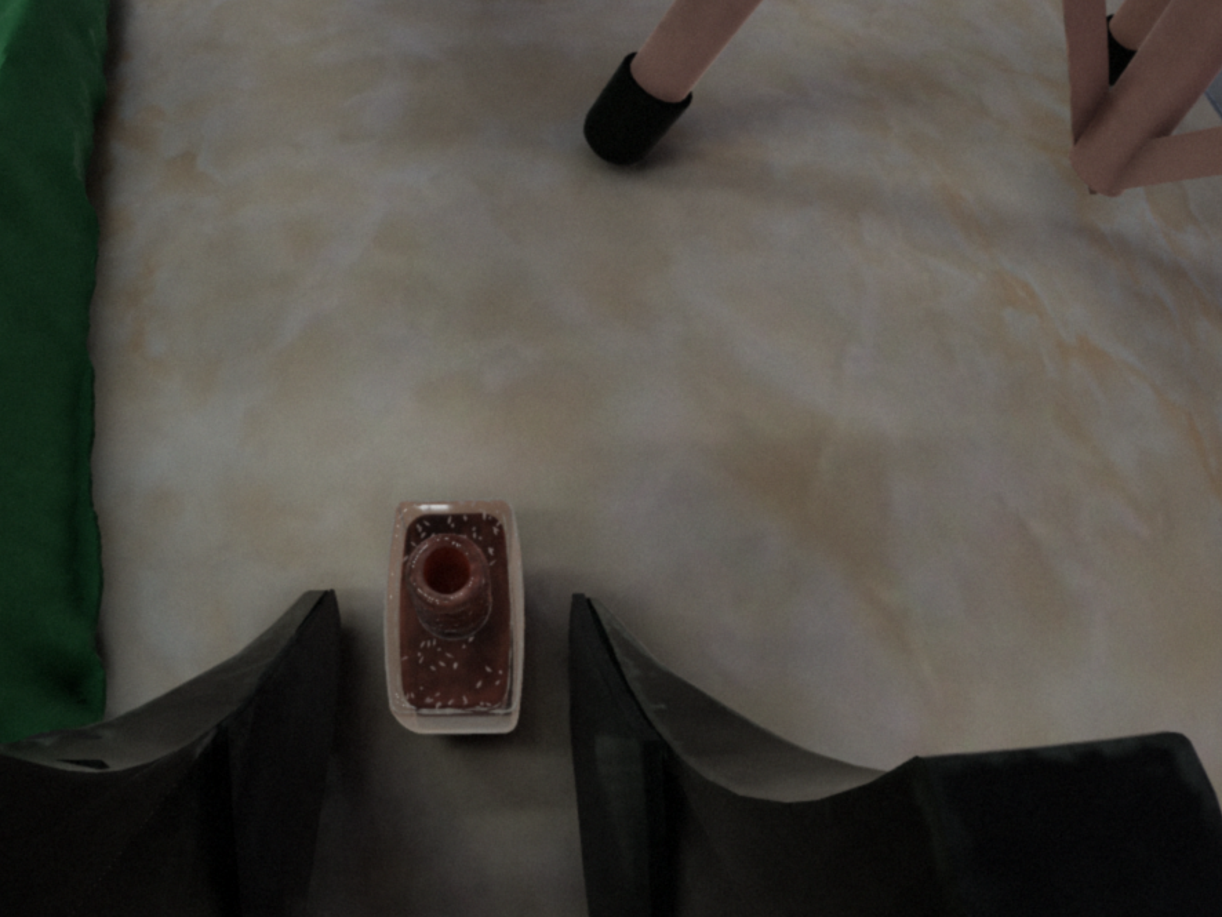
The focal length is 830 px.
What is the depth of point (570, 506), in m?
0.165
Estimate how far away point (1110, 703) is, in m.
0.147
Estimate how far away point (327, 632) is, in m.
0.137
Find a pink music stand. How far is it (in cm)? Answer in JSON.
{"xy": [1193, 11], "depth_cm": 11.7}
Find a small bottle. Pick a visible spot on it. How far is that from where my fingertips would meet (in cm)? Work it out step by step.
Where the fingertips would meet: pixel (452, 587), depth ≈ 14.2 cm
Small bottle: pixel (440, 625), depth ≈ 11.5 cm
Forward = object depth − fingertip depth = 11.5 − 14.2 = -2.7 cm
Right of the fingertips ≈ 0.0 cm
Down from the fingertips ≈ 0.2 cm
Total distance = √(forward² + right² + down²) = √((-2.7)² + 0.0² + 0.2²) = 2.7 cm
